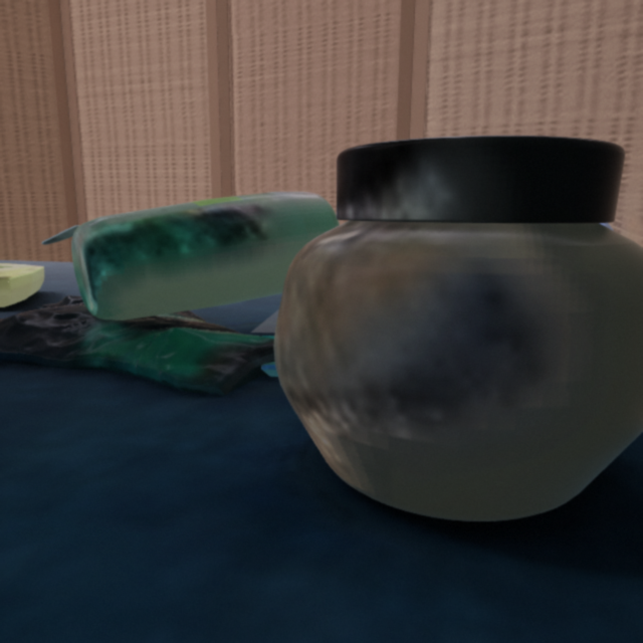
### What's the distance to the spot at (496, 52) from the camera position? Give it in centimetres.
112.8 cm

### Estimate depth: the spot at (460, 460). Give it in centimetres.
11.0 cm

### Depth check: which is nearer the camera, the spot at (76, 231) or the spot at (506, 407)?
the spot at (506, 407)

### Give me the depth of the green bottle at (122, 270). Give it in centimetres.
24.8 cm

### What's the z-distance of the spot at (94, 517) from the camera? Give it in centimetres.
13.0 cm

